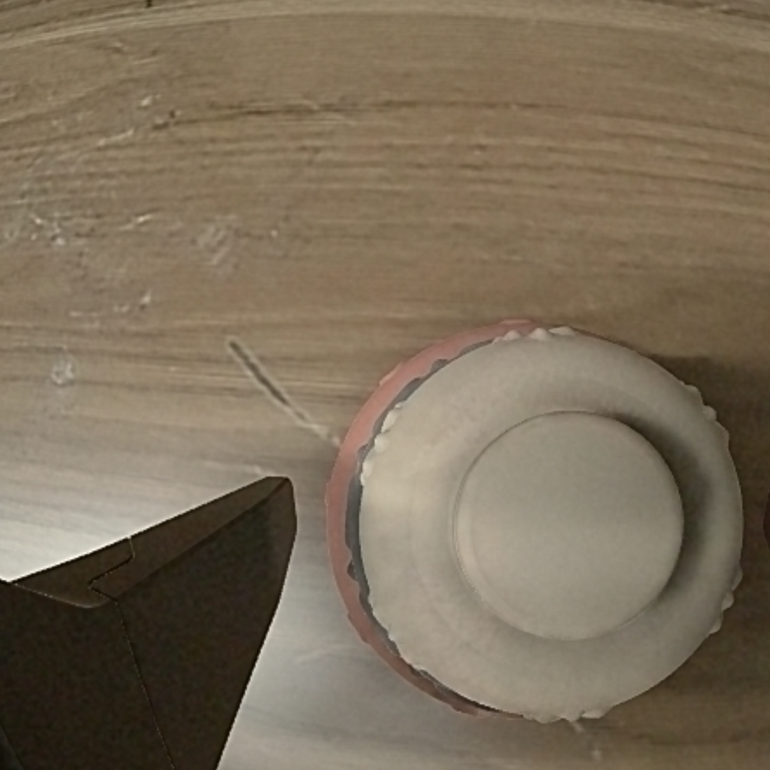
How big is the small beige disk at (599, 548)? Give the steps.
True size ≈ 5.0 cm
Edge pixels: (376, 437), (723, 610)
Size in the image = √((723 − 376)² + (610 − 437)²) = 388 px
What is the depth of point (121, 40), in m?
0.184
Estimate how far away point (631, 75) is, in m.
0.176
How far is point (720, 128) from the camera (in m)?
0.172
